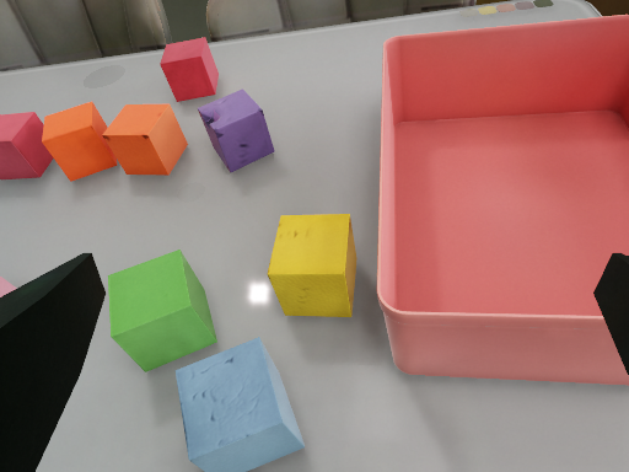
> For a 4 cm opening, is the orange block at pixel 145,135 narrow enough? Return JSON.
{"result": false}
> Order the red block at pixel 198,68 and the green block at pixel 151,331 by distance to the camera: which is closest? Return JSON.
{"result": "green block"}
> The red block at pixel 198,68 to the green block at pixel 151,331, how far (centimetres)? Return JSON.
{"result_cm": 40.4}
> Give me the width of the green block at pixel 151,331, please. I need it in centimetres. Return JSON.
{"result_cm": 8.6}
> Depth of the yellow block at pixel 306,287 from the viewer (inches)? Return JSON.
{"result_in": 13.1}
